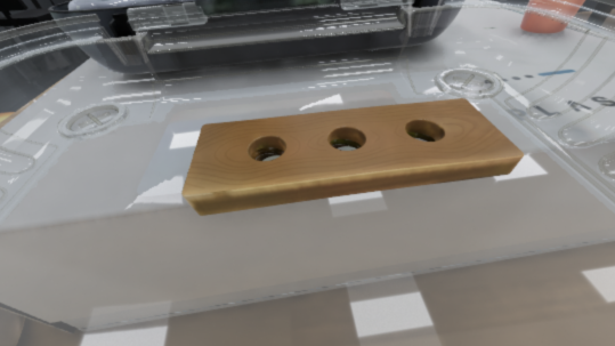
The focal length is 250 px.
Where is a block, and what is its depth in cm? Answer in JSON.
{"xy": [391, 154], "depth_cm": 8.7}
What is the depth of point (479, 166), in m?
0.085
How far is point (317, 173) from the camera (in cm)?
8.3
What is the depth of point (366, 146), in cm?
9.1
